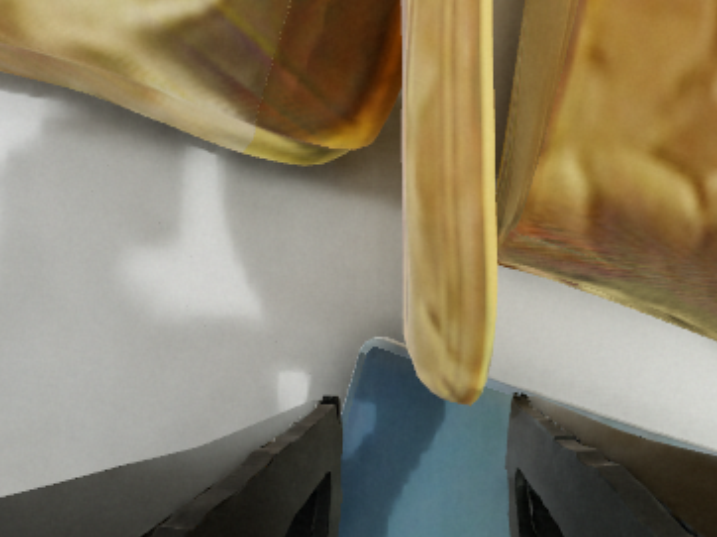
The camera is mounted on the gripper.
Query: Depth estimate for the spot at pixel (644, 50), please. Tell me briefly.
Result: About 62 mm.
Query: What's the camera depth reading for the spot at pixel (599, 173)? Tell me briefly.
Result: Somewhere near 74 mm.
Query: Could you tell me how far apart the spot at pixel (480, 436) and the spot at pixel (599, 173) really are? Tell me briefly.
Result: That's roughly 64 mm.
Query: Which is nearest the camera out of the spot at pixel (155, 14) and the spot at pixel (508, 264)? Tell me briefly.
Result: It's the spot at pixel (155, 14).
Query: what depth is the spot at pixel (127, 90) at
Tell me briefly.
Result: Around 130 mm.
